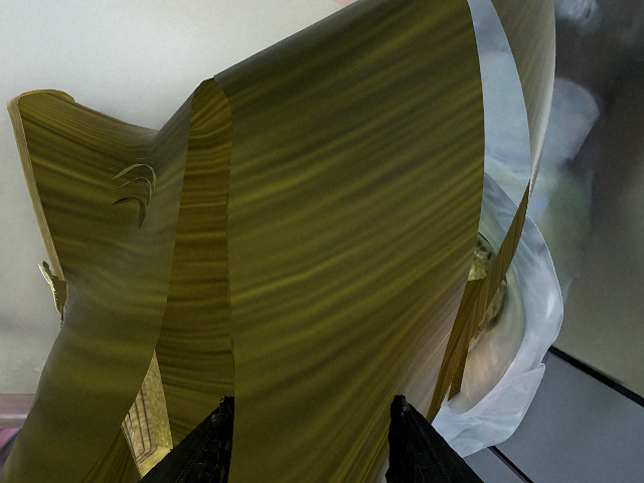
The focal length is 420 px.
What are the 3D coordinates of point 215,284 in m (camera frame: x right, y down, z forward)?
(-0.035, 0.014, 0.141)

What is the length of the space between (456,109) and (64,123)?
0.322ft

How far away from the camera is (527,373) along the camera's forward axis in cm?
72.8

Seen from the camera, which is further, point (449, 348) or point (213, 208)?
point (449, 348)

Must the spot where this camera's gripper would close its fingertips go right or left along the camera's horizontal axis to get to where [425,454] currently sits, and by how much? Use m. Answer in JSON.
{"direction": "right", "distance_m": 0.017}

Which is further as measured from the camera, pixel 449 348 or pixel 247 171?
pixel 449 348

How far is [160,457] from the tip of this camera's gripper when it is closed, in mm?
108

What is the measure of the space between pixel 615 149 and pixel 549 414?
0.560 meters

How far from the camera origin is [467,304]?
0.168m

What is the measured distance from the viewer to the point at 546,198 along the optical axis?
96.2cm

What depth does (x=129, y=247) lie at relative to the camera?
103 mm

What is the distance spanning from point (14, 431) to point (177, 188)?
46.9 cm

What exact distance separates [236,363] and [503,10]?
10.0 cm

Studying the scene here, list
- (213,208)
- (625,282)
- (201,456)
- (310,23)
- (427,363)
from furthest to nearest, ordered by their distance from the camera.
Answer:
(625,282) → (310,23) → (213,208) → (427,363) → (201,456)

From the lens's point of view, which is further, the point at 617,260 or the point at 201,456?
the point at 617,260

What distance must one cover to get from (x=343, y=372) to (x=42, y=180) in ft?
0.313

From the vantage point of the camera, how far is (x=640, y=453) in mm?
666

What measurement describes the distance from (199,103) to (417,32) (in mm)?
51

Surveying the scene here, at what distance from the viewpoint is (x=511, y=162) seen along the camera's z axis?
890mm

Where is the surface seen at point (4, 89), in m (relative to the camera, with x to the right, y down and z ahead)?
(-0.114, -0.055, 0.151)

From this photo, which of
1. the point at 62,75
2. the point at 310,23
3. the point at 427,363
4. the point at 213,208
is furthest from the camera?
the point at 310,23

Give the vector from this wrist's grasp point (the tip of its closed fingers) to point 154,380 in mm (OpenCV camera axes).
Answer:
(-63, 12, 65)

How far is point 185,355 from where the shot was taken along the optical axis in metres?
0.154

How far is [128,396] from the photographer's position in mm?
76

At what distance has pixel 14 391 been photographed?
18.3 centimetres

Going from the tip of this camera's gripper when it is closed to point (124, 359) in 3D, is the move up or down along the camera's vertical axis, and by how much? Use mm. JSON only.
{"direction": "up", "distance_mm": 17}

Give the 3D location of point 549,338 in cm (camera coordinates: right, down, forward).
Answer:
(33.8, 14.4, 62.5)
